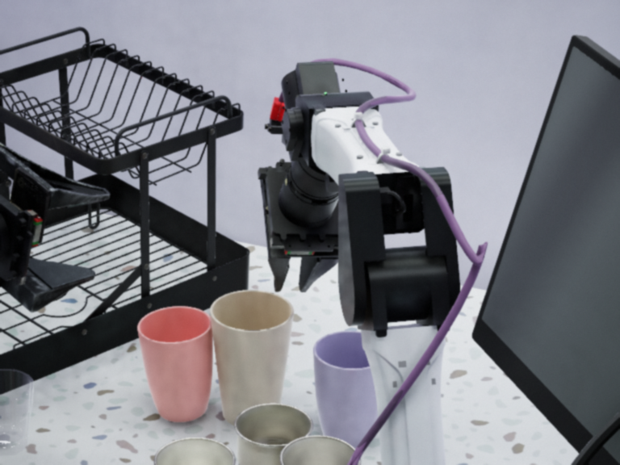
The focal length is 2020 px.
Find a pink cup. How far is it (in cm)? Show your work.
Position in the image: (166, 331)
Opposite edges: (171, 306), (187, 421)
Size in pixels = √((187 - 171)² + (421 - 306)²) = 116 px
True size ≈ 12.3 cm
Distance = focal length × true size / size in pixels = 2020 × 12.3 / 116 = 214.2 cm
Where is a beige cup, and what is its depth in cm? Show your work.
Position in the image: (251, 337)
Opposite edges: (215, 360), (288, 351)
Size in pixels = √((288 - 215)² + (360 - 351)²) = 74 px
True size ≈ 7.7 cm
Distance = focal length × true size / size in pixels = 2020 × 7.7 / 74 = 210.2 cm
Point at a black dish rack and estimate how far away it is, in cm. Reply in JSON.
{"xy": [179, 229], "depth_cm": 244.0}
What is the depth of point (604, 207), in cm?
113.6
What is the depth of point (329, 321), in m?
2.348
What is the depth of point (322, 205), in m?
1.979
